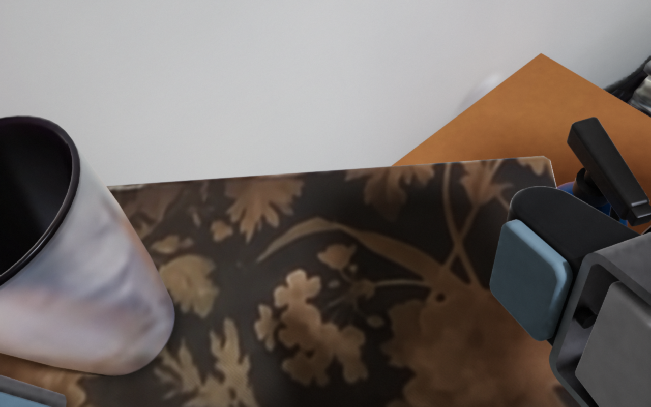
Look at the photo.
How far back from the lens is the spot at column 283, row 124? I need it in meters. Return JSON.
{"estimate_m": 0.529}
How far back from the lens is the spot at column 306, row 115? I need it in meters. Return JSON.
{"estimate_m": 0.539}
How far back from the lens is the spot at column 644, row 180? I need it in meters. Return JSON.
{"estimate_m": 0.589}
How far back from the lens is the spot at column 347, row 391? I need it in meters. Return JSON.
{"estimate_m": 0.265}
How far back from the lens is the spot at column 239, row 84? I need it in meters. Return JSON.
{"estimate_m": 0.464}
How far back from the lens is the spot at column 76, row 401? I need it in meters. Return JSON.
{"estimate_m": 0.289}
From the camera, how far is the spot at column 543, row 282? I need it in meters. Return JSON.
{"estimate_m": 0.105}
What is the Euclidean distance between the spot at column 543, row 282 and the spot at column 306, row 115? I need it in meters. Return JSON.
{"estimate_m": 0.451}
